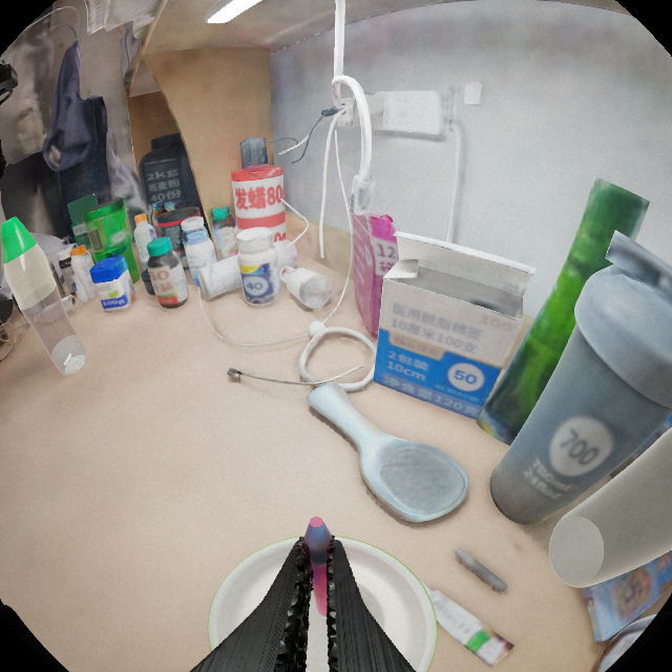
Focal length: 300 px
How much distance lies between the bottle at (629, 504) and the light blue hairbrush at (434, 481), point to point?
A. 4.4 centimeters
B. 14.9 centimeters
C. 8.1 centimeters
B
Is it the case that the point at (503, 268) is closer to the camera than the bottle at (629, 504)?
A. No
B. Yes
A
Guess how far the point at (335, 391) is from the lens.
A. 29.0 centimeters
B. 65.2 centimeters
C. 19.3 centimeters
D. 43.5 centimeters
A
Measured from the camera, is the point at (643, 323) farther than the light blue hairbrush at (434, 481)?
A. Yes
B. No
B
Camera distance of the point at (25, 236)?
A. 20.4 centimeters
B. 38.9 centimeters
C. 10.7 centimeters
A
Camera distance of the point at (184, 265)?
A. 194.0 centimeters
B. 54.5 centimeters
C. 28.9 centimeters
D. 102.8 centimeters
B
